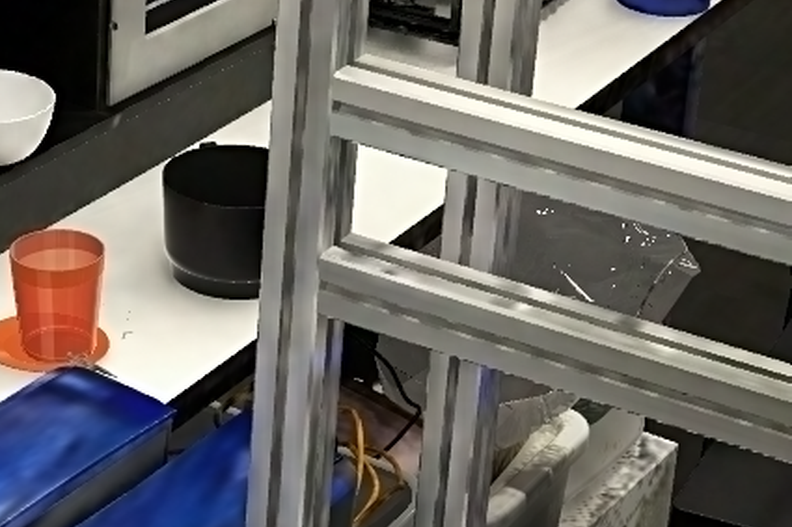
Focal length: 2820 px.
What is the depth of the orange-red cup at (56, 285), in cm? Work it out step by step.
True size ≈ 10.8 cm
Edge pixels: (56, 229), (56, 362)
Size in the image = 362 - 229 = 133 px
Depth = focal length · true size / size in the image = 2820 · 10.8 / 133 = 229.0 cm
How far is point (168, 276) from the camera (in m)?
2.357
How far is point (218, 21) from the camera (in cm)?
258.2
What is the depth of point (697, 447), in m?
3.894
